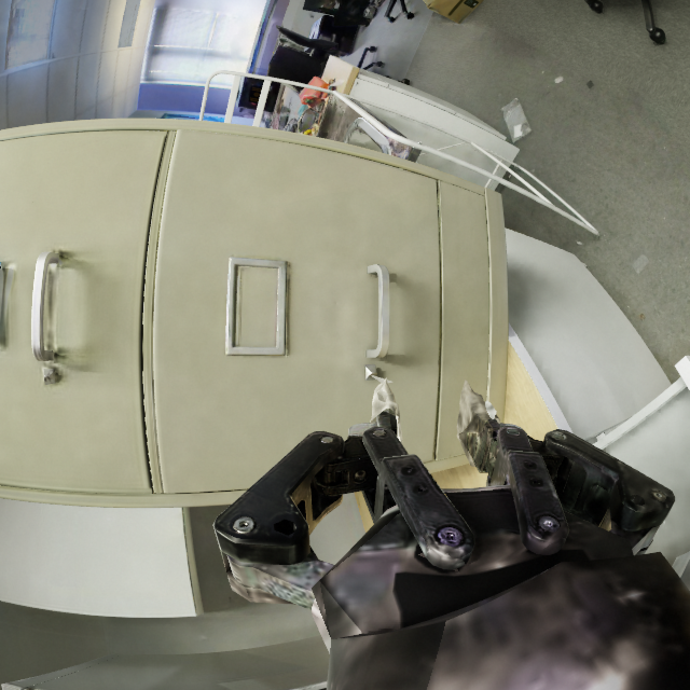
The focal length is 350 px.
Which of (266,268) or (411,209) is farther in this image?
(411,209)

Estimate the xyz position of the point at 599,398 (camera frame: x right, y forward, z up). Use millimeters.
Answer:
(445, 484, -93)

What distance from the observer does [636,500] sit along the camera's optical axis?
0.233ft

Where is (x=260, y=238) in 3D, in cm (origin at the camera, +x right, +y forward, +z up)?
(-7.9, 30.5, 9.9)

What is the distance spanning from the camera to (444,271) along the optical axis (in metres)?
0.392

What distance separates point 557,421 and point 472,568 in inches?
15.47

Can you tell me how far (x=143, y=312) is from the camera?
0.871 ft

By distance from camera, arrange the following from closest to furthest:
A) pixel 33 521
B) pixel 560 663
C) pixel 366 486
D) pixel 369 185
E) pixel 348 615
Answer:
pixel 560 663, pixel 348 615, pixel 366 486, pixel 369 185, pixel 33 521

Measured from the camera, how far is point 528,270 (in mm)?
717

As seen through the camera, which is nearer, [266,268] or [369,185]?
[266,268]

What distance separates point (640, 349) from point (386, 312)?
90.8 cm

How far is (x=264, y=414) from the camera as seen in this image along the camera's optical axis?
12.28 inches

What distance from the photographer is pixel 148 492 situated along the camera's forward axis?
0.872ft

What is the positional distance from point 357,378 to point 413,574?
0.289m

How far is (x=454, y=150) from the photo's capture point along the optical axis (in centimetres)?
129.4

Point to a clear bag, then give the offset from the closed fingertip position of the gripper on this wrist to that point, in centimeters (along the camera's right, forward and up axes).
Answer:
(519, 130), offset (80.4, 113.0, 106.7)

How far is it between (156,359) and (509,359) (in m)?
0.428

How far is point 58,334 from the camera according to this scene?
23.1 cm
